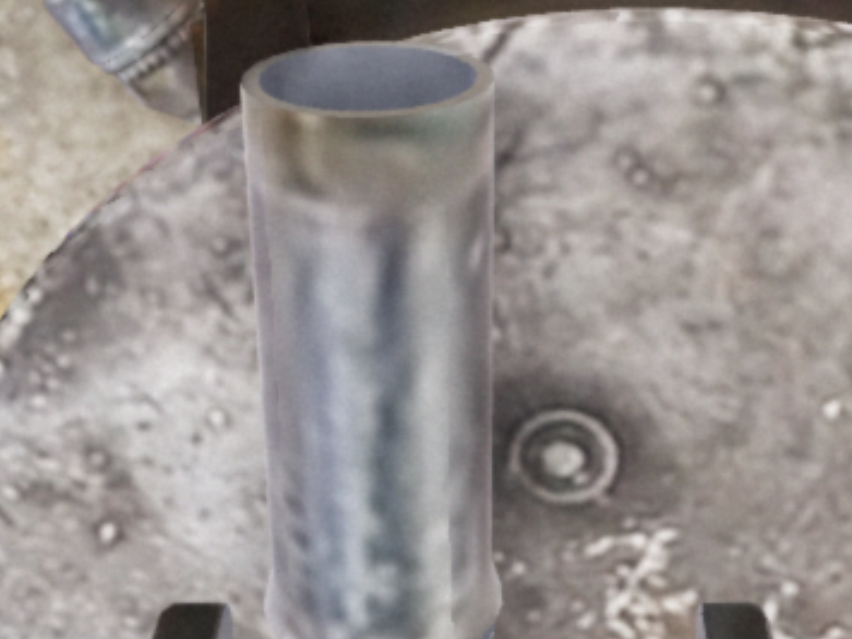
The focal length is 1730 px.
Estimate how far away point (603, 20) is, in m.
0.21
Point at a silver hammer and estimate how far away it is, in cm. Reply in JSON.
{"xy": [344, 130], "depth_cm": 18.9}
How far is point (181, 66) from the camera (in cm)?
46.3
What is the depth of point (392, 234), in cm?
19.5
